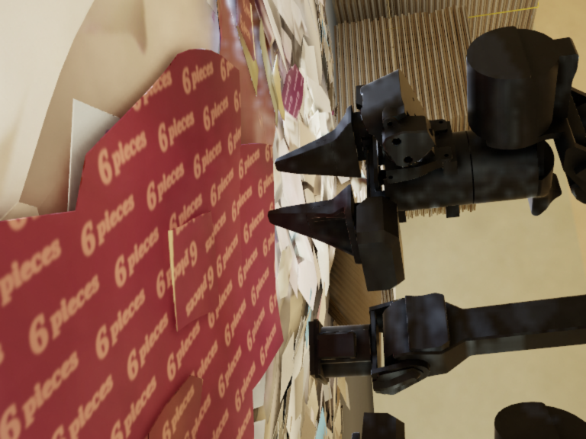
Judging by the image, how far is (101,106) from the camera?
1.166 feet

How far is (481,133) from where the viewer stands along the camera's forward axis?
43.8 centimetres

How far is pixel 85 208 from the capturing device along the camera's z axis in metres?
0.323

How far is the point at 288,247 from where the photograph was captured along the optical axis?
0.772 m

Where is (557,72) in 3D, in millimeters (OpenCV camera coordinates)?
(170, -94, 407)

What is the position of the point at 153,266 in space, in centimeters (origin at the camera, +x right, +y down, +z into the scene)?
(-8.8, 3.0, 40.2)

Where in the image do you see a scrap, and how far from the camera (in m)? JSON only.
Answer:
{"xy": [269, 82], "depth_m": 0.828}

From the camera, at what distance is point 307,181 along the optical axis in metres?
1.022

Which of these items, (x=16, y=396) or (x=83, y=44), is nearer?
(x=16, y=396)

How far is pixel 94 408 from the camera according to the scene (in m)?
0.338

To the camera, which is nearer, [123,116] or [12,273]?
[12,273]

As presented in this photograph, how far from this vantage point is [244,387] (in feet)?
1.867

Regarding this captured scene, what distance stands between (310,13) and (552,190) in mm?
911

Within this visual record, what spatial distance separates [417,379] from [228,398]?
22.9 cm

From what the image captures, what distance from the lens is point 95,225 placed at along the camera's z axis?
0.333 metres

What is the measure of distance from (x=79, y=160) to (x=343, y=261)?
1.013 meters

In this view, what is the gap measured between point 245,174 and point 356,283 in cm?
73.0

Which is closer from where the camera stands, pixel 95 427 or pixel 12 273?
pixel 12 273
